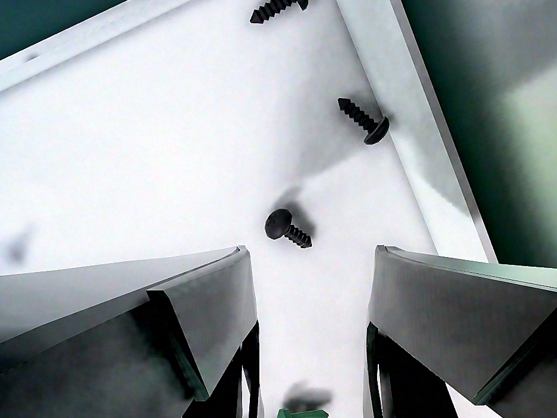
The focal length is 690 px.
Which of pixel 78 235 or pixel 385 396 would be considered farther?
pixel 78 235

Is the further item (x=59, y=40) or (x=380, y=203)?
(x=380, y=203)

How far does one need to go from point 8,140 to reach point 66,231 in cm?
1.7

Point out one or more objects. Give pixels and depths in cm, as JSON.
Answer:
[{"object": "tiny screw", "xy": [283, 226], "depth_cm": 11.2}, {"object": "small dark screw", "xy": [373, 136], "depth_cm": 11.2}]

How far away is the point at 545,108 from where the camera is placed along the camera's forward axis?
0.13 metres

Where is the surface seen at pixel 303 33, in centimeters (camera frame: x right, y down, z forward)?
(0.4, -2.8, 11.2)

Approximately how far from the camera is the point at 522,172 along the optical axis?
0.13 m

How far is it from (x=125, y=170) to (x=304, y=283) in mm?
37

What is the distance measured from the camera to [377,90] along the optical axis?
0.12 m

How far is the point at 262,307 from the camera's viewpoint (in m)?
0.12

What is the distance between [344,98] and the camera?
0.374 ft

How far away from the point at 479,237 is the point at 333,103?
3.2 cm

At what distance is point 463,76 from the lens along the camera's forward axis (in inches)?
4.80

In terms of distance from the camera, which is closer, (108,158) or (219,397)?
(219,397)

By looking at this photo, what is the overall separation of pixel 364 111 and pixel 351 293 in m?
0.03

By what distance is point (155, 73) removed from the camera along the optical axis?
108mm

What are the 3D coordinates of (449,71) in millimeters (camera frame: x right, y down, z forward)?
(30, -24, 121)

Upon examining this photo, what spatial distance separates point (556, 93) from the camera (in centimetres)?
12.7
